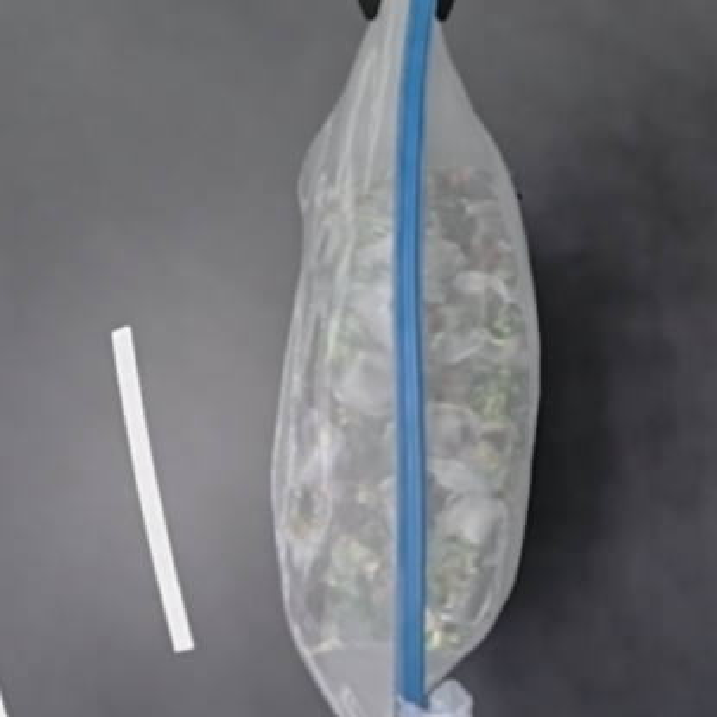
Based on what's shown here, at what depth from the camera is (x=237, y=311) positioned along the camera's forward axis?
12.10 inches

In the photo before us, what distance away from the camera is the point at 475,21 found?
33.0 cm

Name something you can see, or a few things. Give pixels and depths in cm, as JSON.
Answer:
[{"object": "clear resealable bag", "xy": [431, 244], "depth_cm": 12.3}]

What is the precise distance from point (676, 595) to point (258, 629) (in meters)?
0.184

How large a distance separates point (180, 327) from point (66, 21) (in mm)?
220

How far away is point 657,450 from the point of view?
0.908 ft

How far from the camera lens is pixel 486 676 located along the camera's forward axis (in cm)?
26.3

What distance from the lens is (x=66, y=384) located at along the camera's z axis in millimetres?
310

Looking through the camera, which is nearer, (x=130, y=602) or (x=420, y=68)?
(x=420, y=68)

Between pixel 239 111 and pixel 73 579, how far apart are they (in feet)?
0.777

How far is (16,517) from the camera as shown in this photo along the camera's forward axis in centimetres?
29.9

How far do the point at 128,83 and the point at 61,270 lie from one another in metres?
0.107

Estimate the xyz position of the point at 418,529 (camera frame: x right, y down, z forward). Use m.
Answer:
(0.008, 0.022, 0.088)

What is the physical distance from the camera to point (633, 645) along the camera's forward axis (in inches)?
10.22

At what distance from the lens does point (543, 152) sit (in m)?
0.311

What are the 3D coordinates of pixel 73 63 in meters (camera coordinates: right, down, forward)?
(-0.159, -0.176, 0.351)
